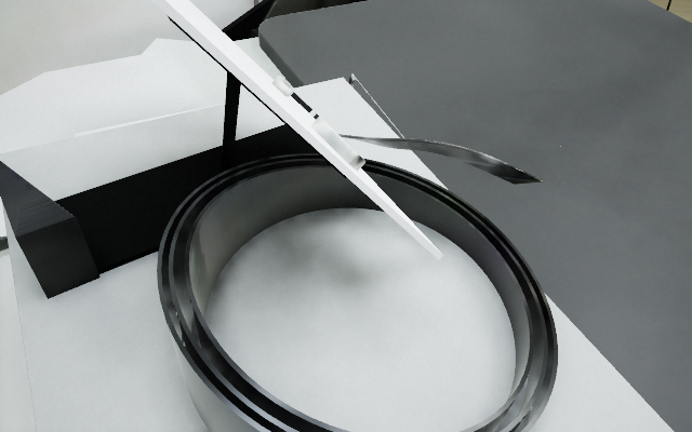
Question: From the camera, how far is the white board at x=337, y=149?
Answer: 11.3 inches from the camera.

Question: From the camera, how far is the surface at x=220, y=334?
Answer: 13.7 inches from the camera.

Question: From the camera, how far is the surface at x=503, y=376?
Answer: 13.4 inches from the camera.

Question: From the camera, how far is the surface at x=358, y=85?
Answer: 28.5 inches from the camera.

Question: From the camera, how far is the surface at x=382, y=340?
Answer: 13.9 inches from the camera.

Question: From the camera, how far is the surface at x=18, y=156?
Answer: 17.8 inches from the camera.

